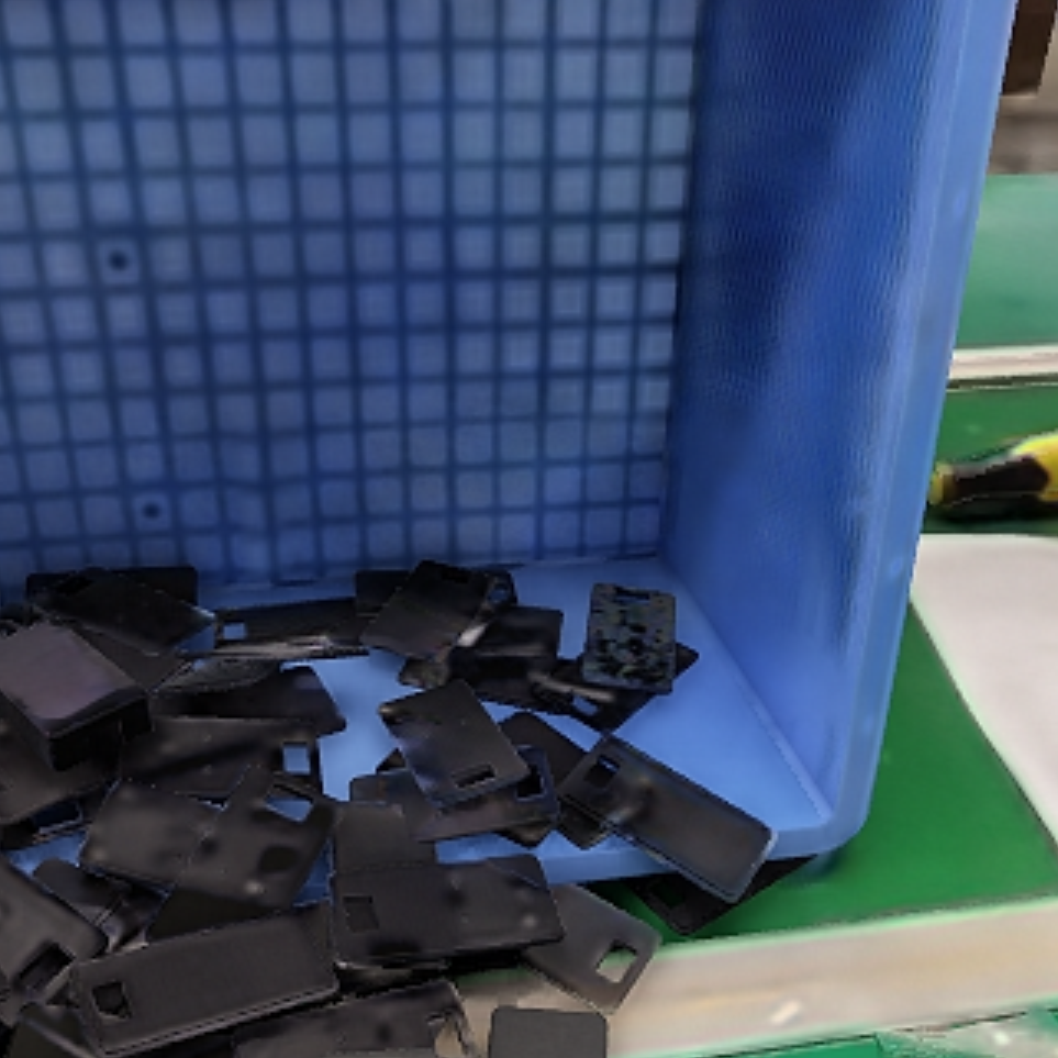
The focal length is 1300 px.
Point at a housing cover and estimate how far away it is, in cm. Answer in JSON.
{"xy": [235, 987], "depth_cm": 36.0}
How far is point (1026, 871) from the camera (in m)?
0.46
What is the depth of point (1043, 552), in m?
0.64
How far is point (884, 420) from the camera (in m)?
0.37
